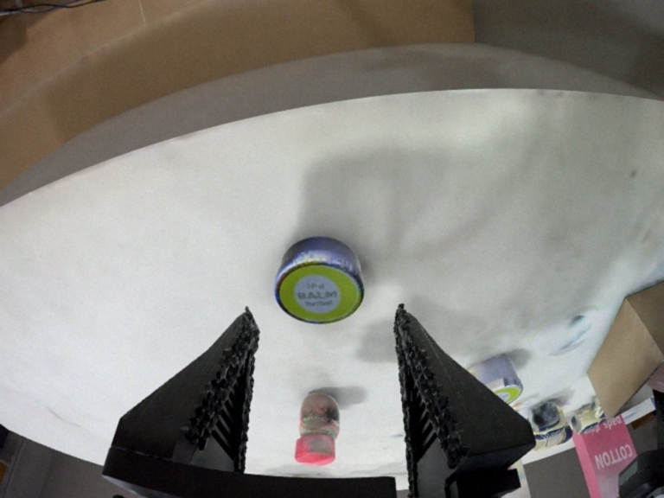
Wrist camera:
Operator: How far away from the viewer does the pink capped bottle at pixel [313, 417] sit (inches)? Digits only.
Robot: 8.2
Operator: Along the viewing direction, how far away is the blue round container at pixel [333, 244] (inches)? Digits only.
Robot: 5.6
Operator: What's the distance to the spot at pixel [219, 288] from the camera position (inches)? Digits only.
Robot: 6.6
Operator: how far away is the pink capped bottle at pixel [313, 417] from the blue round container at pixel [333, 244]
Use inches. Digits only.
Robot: 5.4
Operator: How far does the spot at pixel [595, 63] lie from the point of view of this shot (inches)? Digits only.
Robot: 19.2
